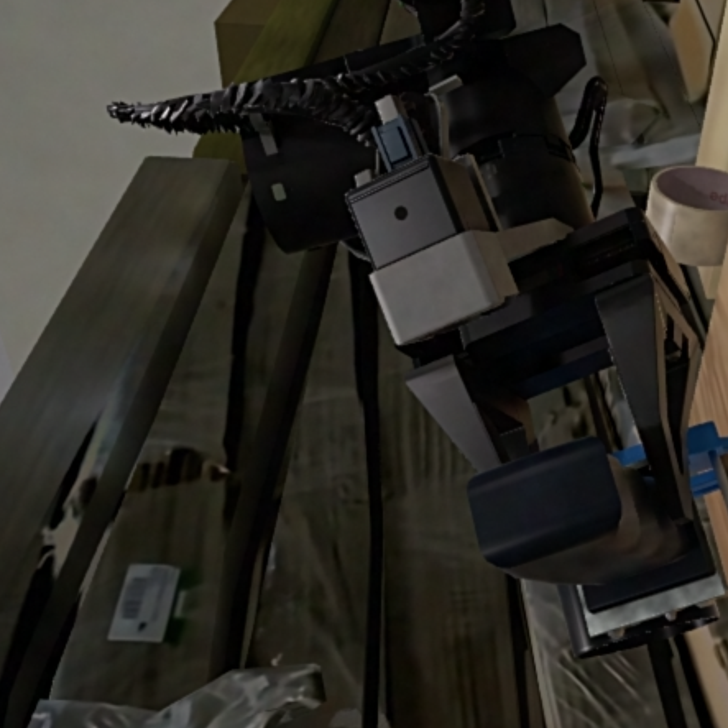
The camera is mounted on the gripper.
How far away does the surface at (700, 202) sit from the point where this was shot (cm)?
Approx. 73.6cm
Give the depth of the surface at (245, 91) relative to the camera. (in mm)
Approx. 283mm
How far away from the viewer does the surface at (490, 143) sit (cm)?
Approx. 35.2cm
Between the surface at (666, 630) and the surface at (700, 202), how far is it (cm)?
Approx. 42.2cm
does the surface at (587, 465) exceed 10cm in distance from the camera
Yes
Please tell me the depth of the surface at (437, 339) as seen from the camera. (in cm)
Approx. 34.2cm
